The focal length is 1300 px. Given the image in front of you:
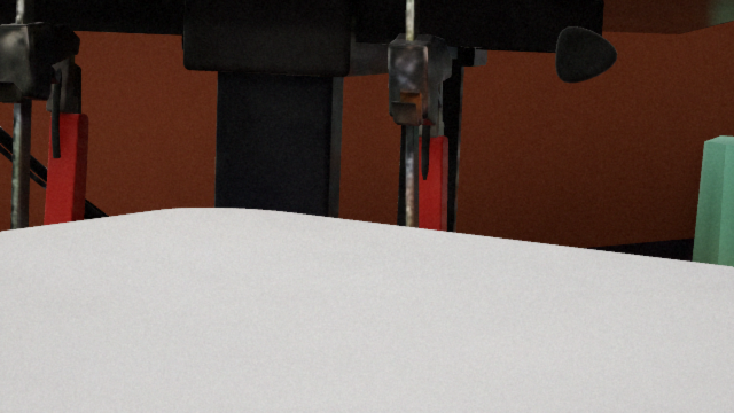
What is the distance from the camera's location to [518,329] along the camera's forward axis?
1.113 feet

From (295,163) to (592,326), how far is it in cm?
42.5

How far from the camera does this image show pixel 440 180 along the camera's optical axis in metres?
0.72

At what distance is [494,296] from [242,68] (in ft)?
1.28

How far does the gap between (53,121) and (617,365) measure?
510mm

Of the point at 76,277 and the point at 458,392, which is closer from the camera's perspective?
the point at 458,392

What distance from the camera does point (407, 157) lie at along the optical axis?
2.142 feet

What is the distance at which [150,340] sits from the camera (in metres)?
0.30

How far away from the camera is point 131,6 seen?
2.537ft

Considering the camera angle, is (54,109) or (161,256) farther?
(54,109)

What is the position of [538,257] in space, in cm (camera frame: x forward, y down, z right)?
(47.0, 1.8, 6.2)

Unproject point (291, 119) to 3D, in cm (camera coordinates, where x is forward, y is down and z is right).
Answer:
(75.6, -5.0, -4.4)

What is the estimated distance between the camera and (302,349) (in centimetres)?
30.1

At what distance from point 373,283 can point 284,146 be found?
37.4 cm

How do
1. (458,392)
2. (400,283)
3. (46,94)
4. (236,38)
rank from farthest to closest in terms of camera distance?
(236,38) → (46,94) → (400,283) → (458,392)

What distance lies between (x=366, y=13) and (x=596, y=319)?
1.378 feet

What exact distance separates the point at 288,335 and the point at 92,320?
0.157 ft

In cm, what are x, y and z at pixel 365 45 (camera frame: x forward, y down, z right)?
(78.6, -9.7, -0.1)

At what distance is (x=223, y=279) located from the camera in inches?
15.09

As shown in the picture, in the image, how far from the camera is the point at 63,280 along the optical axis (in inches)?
14.36

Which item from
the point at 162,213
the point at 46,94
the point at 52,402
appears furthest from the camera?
the point at 46,94

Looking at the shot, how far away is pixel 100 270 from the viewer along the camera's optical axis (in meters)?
0.39

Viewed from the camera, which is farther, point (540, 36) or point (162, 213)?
point (540, 36)
